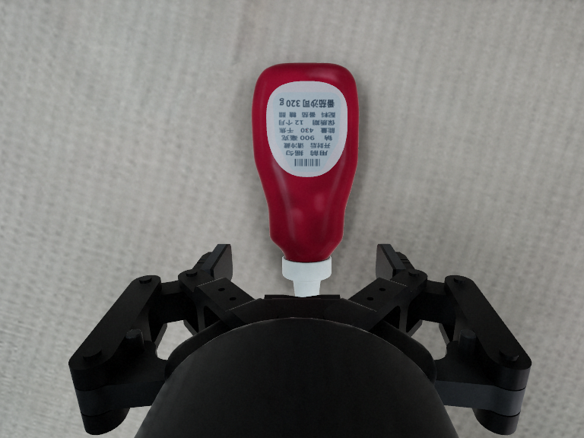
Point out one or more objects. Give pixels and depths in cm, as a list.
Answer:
- red ketchup bottle (319, 160): 23.3 cm

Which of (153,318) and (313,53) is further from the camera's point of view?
(313,53)

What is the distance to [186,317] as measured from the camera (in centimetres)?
15.2

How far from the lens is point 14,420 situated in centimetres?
32.2

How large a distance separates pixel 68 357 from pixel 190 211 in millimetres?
176

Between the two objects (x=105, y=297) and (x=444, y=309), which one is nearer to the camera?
(x=444, y=309)

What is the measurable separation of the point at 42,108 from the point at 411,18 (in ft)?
1.007

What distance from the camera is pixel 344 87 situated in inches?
8.97

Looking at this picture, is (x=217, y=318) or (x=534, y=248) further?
(x=534, y=248)

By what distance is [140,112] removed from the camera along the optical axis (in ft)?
0.916

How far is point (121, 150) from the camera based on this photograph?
0.932 feet

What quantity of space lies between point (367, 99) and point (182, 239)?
0.638 ft

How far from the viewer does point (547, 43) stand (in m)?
0.255

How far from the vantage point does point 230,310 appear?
0.110m

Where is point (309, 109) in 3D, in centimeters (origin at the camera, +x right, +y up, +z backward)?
(1.3, 7.6, -22.8)

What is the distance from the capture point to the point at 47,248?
29.8cm

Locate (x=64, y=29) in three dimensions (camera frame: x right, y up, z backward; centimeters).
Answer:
(-18.1, 15.1, -27.4)

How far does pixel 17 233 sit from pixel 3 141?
0.078 metres
